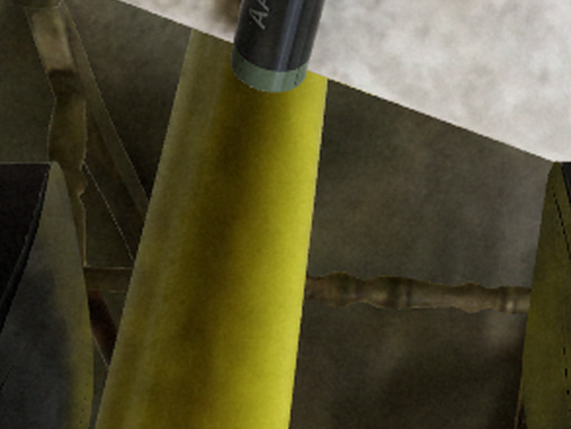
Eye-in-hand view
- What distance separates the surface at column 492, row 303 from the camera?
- around 74.7 centimeters
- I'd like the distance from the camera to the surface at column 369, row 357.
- around 121.3 centimeters
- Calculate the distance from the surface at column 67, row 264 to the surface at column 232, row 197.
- around 34.5 centimeters
